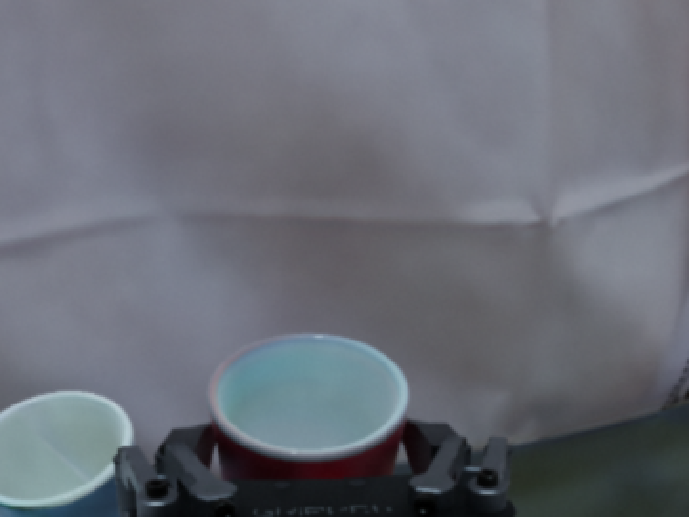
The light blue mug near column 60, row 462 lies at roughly 23.4 centimetres from the camera.
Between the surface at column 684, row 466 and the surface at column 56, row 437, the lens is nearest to the surface at column 56, row 437.
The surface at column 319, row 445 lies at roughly 25.5 centimetres from the camera.
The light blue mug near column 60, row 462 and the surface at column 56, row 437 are 1.7 centimetres apart.
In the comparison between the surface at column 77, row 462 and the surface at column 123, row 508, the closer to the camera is the surface at column 123, row 508.
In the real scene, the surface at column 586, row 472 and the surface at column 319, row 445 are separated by 19.5 centimetres, point to point.
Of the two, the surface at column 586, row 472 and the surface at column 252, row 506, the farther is the surface at column 586, row 472.
